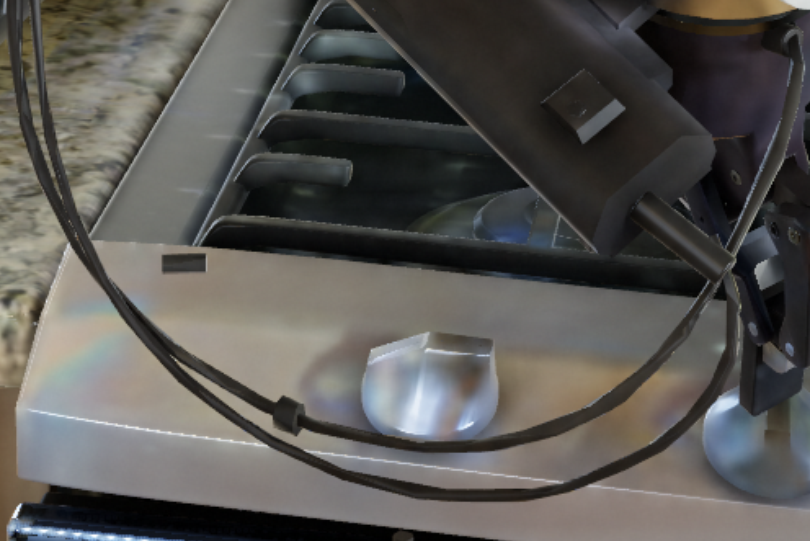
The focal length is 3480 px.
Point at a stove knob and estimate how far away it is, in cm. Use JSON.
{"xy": [412, 404], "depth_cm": 117.7}
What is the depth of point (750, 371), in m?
1.12
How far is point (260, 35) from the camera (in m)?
1.52
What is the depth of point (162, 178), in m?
1.35
